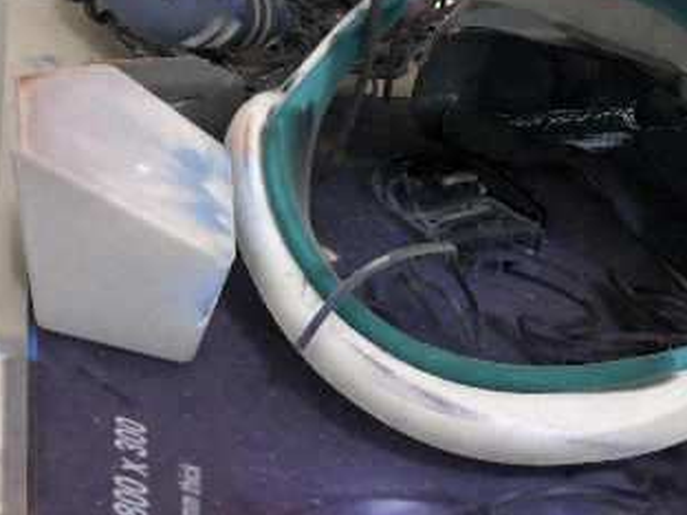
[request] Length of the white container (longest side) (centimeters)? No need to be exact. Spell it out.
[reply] Ten centimetres.
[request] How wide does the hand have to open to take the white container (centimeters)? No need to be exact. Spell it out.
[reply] Seven centimetres.
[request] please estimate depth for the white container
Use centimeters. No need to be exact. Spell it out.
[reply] Twenty-four centimetres.
